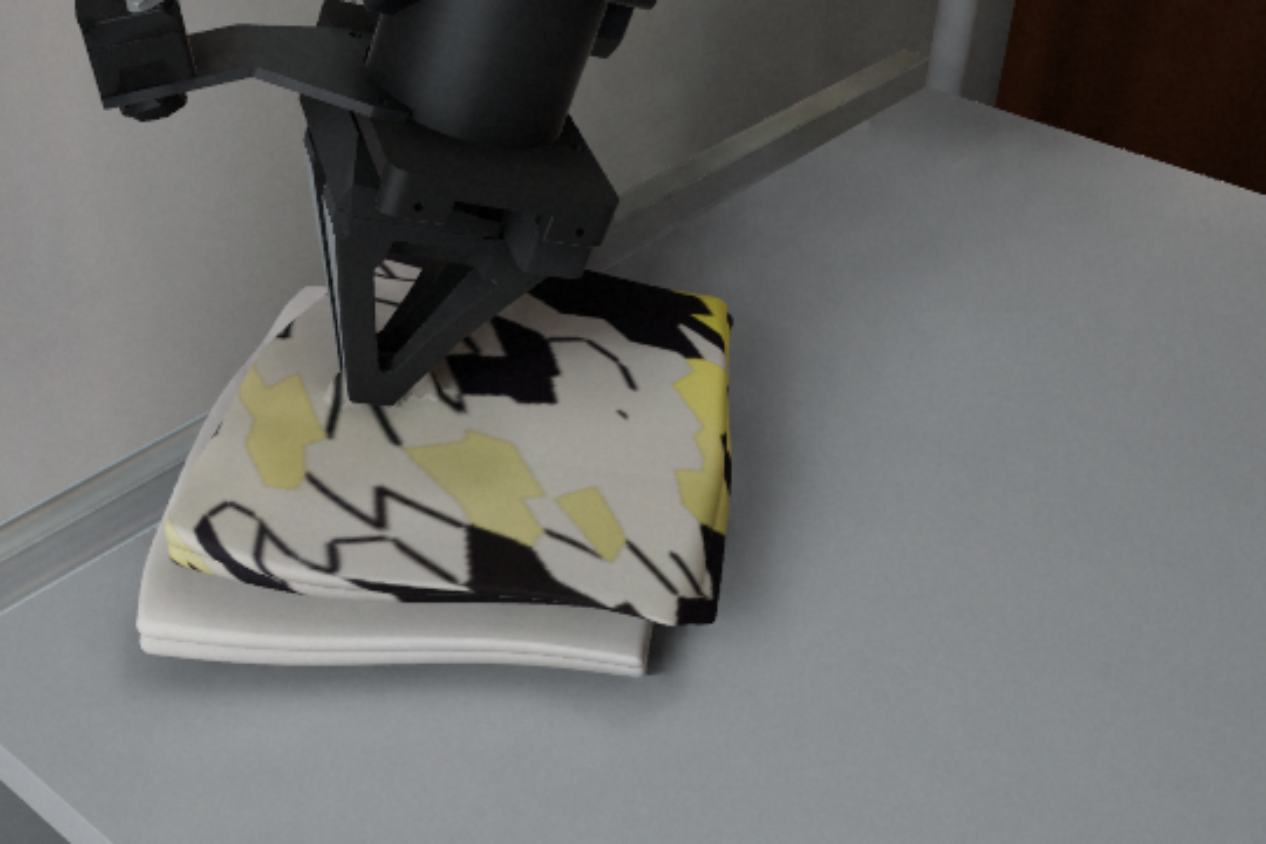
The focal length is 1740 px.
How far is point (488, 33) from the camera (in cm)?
43.9
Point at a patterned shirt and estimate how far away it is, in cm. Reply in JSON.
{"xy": [636, 472], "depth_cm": 51.6}
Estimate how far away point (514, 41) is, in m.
0.441
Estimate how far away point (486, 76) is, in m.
0.446
